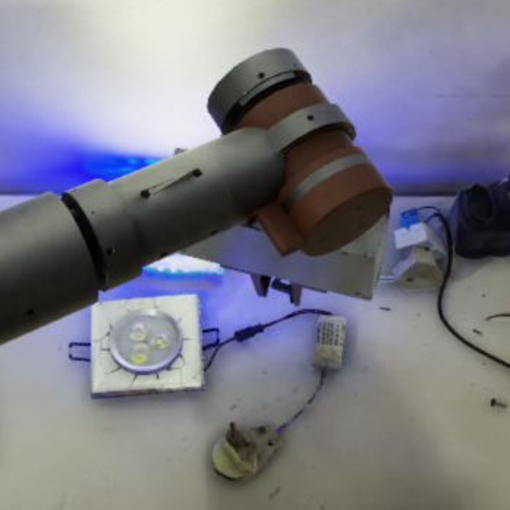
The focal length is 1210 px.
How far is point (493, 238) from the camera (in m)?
0.951
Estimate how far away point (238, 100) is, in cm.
61.8
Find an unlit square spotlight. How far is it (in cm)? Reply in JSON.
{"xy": [123, 336], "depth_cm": 91.6}
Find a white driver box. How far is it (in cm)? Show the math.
Pixel: (330, 358)
Opposite edges: (326, 366), (332, 316)
Size in the image = √((332 - 326)² + (366 - 316)²) = 50 px
True size ≈ 3.9 cm
Distance = focal length · true size / size in the image = 1210 · 3.9 / 50 = 94.4 cm
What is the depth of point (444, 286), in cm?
95.0
